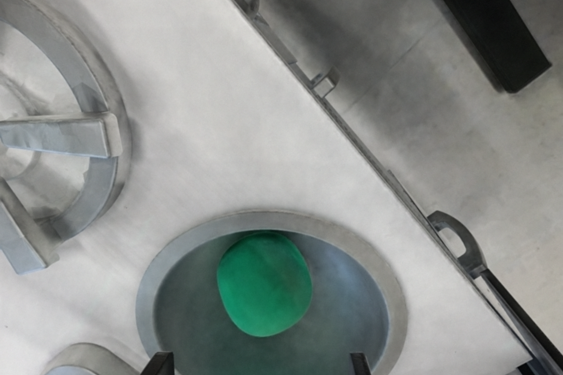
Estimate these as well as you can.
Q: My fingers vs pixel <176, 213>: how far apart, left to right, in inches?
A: 1.9 to the left
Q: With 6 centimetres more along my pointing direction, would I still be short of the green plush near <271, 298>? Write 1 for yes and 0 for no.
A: 0
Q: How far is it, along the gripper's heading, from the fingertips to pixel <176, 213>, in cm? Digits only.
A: 3.3
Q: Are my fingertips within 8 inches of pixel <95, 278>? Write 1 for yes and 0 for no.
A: 1
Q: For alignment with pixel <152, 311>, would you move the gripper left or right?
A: left
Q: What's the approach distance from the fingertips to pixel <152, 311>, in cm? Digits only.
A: 4.6
